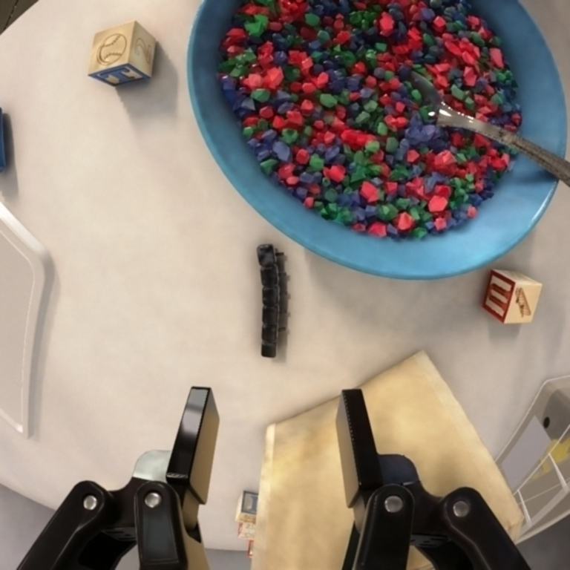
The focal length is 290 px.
Between the spoon at (549, 162) and point (236, 464), the distance is 33.0 cm.
The depth of the black segmented strip at (272, 281) is 16.9 cm.
The spoon at (549, 162) lies at roughly 8.5 cm from the camera.
Measured point to point, the letter block at (111, 61) and the black segmented strip at (272, 281) are 16.3 cm apart.
Relative to the camera, point (444, 217) sits at a depth of 12.1 cm.
Measured from the camera, the closer of the letter block at (111, 61) and point (236, 334) is the letter block at (111, 61).
Going straight from point (236, 334) to point (444, 217) covers 14.6 cm.
Of point (440, 102) and point (456, 356), the shallower in depth is point (440, 102).
